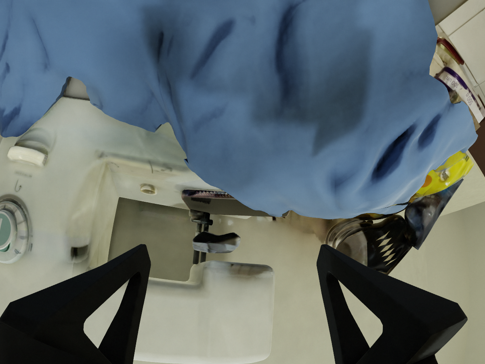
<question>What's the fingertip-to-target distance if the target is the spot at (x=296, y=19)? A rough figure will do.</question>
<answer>roughly 5 inches</answer>
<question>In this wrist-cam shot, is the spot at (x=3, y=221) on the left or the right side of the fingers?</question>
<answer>left</answer>
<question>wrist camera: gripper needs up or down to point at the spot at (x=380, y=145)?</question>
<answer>up</answer>
